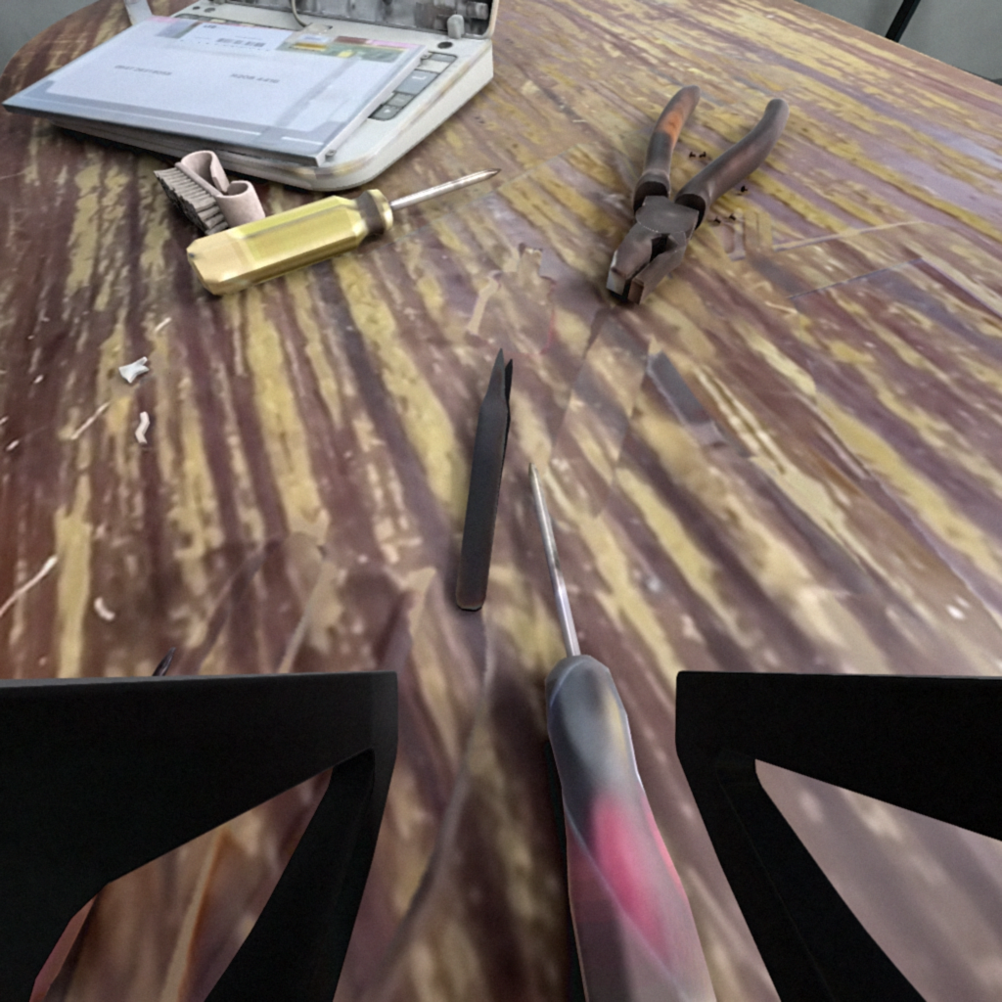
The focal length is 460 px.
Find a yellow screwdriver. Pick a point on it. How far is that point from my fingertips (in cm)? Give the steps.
Where the fingertips would meet: pixel (536, 710), depth ≈ 8.0 cm
Yellow screwdriver: pixel (245, 252), depth ≈ 20.7 cm
Forward = object depth − fingertip depth = 20.7 − 8.0 = 12.7 cm
Right of the fingertips ≈ -12.1 cm
Down from the fingertips ≈ -14.8 cm
Distance = √(forward² + right² + down²) = √(12.7² + (-12.1)² + (-14.8)²) = 23.0 cm
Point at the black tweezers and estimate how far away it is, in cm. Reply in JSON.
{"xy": [482, 482], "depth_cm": 15.7}
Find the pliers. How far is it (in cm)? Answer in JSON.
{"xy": [668, 229], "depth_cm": 21.8}
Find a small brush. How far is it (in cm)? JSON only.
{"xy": [204, 205], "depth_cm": 23.1}
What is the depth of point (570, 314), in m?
0.21
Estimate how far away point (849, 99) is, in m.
0.32
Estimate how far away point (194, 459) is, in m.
0.17
